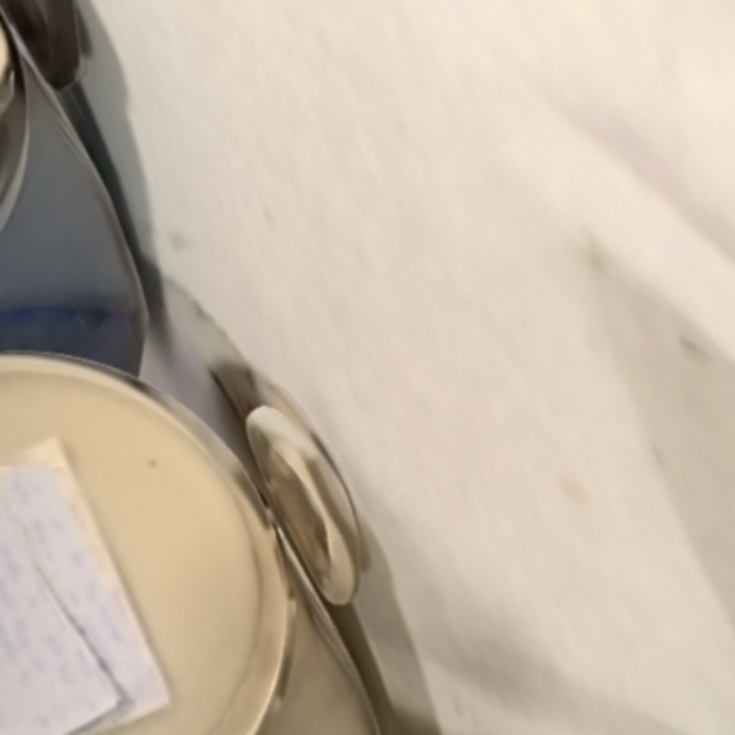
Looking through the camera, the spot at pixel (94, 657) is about 96 centimetres away.
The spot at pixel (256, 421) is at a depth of 107 centimetres.
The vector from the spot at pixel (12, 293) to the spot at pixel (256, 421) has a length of 16 centimetres.
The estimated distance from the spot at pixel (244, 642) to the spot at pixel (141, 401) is 14 centimetres.
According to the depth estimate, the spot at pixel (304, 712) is 104 centimetres from the camera.
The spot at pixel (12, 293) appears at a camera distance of 111 centimetres.
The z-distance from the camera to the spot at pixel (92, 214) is 116 centimetres.
